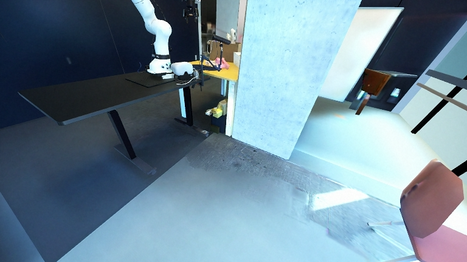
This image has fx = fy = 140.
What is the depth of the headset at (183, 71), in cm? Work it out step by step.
Physical span ≈ 18.1 cm
Endpoints: (172, 71), (193, 71)
Span in the image = 193 − 172 = 21 px
Distance = focal length × physical span ÷ span in the image = 140 × 18.1 ÷ 21 = 120.7 cm
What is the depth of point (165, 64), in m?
1.30
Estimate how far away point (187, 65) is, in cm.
130.2
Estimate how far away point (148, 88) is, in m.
1.15
